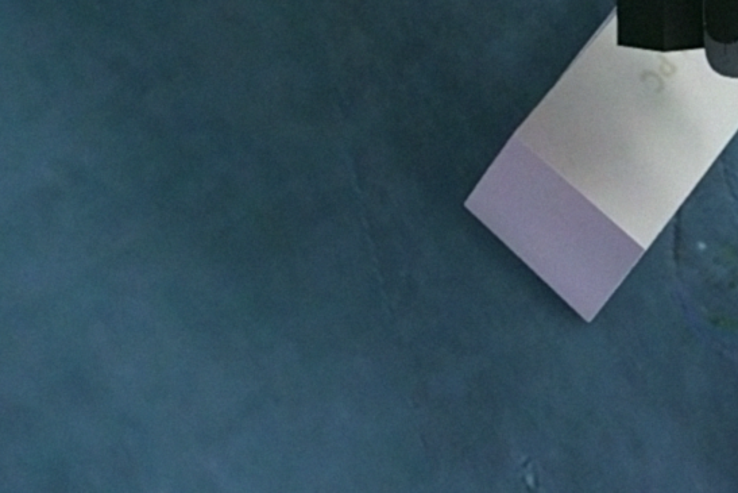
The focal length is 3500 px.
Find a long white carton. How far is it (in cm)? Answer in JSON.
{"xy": [629, 149], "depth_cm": 118.8}
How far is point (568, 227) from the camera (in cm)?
118.2
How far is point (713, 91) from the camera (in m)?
1.218
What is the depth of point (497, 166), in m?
1.185
